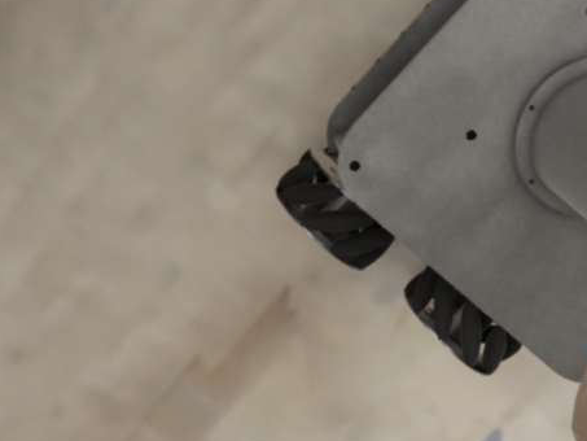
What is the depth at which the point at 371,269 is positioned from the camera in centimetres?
135.5

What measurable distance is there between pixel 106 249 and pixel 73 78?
278 mm

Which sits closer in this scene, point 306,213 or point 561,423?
point 306,213

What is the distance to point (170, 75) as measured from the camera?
1230mm

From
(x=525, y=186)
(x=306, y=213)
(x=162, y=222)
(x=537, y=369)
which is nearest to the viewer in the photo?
(x=525, y=186)

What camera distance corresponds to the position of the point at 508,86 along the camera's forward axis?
96.6cm

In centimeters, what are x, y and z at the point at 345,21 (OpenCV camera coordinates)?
(7.6, -29.3, 122.0)

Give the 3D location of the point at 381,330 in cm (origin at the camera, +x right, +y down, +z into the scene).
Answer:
(14.7, 18.3, 139.3)

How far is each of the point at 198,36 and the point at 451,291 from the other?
1.717 feet

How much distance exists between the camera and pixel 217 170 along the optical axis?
1283 mm

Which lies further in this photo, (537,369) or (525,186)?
(537,369)

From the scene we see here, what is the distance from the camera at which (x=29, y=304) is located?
1.339m

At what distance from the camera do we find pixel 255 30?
121.6cm

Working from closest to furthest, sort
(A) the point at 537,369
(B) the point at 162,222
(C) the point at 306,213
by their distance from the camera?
(C) the point at 306,213 < (B) the point at 162,222 < (A) the point at 537,369

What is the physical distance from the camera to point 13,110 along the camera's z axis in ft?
4.041

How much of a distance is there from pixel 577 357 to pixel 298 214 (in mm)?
410

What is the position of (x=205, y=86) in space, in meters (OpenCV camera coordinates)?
(-0.133, -0.202, 1.238)

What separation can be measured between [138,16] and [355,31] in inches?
12.64

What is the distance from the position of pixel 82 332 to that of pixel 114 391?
0.399 ft

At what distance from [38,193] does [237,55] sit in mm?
382

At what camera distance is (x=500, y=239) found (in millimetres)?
1029

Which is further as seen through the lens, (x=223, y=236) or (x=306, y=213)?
(x=223, y=236)

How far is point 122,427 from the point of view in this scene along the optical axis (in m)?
1.427
